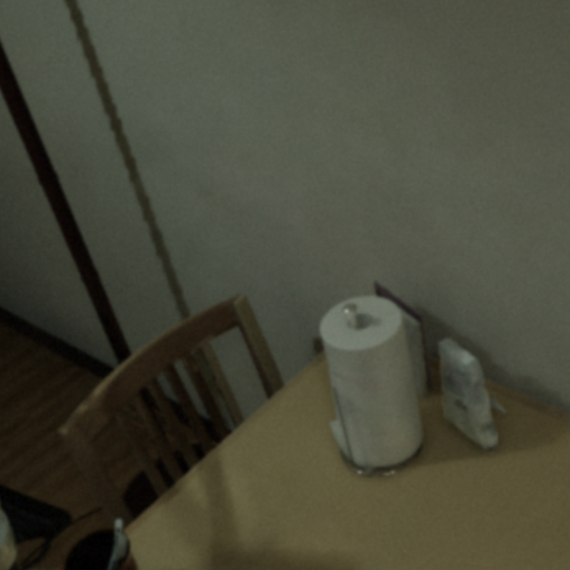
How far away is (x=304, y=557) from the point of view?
1481 millimetres

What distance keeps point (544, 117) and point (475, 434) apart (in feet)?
1.917

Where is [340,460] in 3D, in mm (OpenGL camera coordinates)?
(103, -317, -1629)

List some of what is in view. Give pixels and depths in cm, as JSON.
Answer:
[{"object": "white bag", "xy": [460, 398], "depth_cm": 154.1}, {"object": "chair", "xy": [97, 399], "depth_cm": 177.4}, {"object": "white paper towel roll", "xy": [358, 357], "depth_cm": 143.3}]

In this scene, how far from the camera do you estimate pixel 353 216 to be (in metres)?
1.723

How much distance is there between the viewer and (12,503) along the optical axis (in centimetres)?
121.2

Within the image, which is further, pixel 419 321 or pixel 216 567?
pixel 419 321

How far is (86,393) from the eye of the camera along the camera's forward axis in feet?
10.496

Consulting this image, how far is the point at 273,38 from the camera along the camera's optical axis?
1591mm

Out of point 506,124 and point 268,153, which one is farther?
point 268,153

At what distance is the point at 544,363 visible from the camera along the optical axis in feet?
5.192

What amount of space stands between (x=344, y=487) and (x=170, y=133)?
894mm

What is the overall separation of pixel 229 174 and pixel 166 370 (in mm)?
435

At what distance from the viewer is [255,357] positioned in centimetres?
199.7

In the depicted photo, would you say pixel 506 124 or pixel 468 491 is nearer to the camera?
pixel 506 124

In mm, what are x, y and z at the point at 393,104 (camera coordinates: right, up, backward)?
(182, 303, -1475)

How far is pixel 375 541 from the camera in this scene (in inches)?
57.97

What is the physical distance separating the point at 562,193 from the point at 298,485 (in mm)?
694
